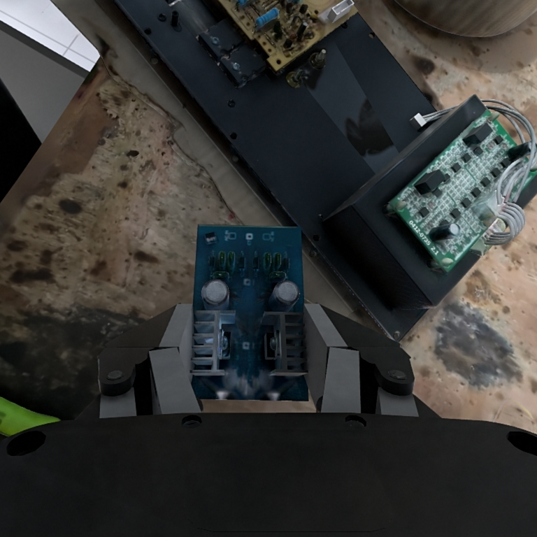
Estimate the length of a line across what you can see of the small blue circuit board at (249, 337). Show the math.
Actual size ≈ 8.0 cm
Opposite edges: (248, 400), (252, 225)
Size in pixels = sqrt((252 - 248)^2 + (400 - 225)^2) = 175 px
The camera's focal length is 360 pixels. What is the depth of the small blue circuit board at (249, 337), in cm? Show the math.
Depth = focal length * actual size / size in pixels = 360 * 8.0 / 175 = 16.5 cm
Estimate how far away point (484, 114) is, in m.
0.220
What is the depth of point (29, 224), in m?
0.217
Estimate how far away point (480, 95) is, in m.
0.317
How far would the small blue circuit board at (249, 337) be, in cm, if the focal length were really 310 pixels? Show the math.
Depth = focal length * actual size / size in pixels = 310 * 8.0 / 175 = 14.2 cm
